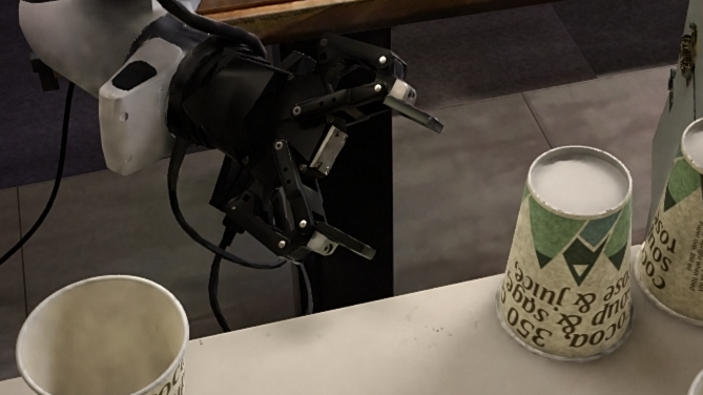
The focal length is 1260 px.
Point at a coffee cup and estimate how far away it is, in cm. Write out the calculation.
Location: (544, 274)
Endpoints: (564, 146), (564, 362)
Size in the image = 362 − 146 = 216 px
Actual size ≈ 13.6 cm
Distance from the camera = focal length × actual size ÷ size in the image = 1260 × 13.6 ÷ 216 = 79.3 cm
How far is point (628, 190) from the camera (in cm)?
73.3
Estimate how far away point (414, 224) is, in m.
2.091
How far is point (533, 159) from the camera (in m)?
2.207
